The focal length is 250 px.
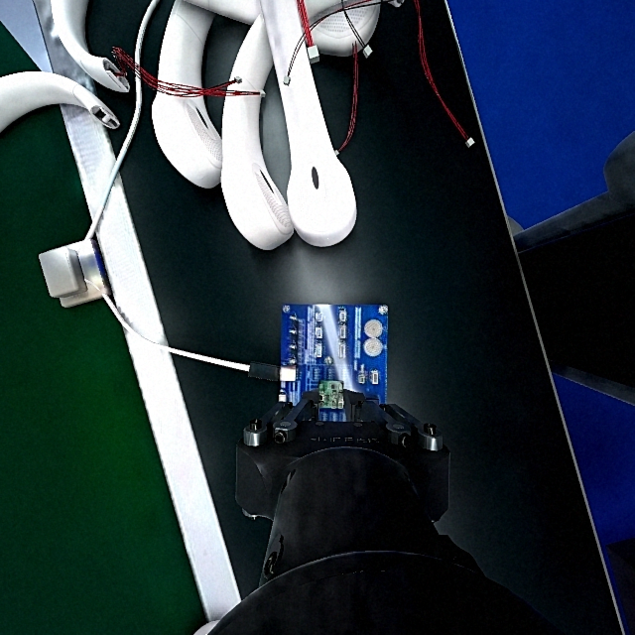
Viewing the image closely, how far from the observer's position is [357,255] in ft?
0.842

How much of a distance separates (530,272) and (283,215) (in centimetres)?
32.4

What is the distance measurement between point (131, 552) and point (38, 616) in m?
0.121

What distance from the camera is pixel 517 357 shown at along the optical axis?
25.5 centimetres

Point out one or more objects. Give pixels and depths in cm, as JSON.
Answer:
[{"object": "small stacked box", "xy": [65, 285], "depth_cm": 23.9}, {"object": "white curved neckband", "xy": [315, 161], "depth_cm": 22.8}]

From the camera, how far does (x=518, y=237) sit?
344 millimetres

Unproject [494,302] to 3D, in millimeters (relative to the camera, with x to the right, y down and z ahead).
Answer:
(180, -16, 255)

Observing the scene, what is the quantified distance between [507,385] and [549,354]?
13.7 centimetres

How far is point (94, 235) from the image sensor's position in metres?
0.261

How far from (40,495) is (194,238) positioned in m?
0.314

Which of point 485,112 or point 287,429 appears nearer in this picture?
point 287,429

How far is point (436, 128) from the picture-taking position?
255mm

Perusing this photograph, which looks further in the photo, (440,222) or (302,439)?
(440,222)

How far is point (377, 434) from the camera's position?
0.397ft

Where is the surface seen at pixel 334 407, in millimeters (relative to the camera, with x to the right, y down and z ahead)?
(15, 80, 223)

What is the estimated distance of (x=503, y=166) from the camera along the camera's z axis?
0.995 metres

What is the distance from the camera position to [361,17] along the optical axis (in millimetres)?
216

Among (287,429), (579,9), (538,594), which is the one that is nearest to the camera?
(287,429)
